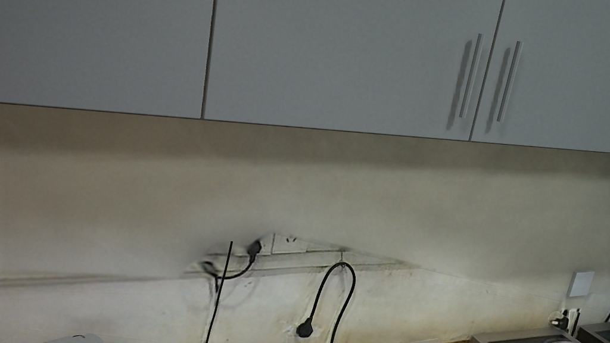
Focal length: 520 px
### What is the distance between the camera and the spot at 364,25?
Roughly 28.7 inches.

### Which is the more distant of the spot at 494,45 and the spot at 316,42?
The spot at 494,45.

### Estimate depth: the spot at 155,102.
Roughly 25.5 inches.

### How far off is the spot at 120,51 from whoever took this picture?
Roughly 24.2 inches.

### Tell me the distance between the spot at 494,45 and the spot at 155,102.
Roughly 21.0 inches.

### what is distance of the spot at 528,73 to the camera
Roughly 34.4 inches.

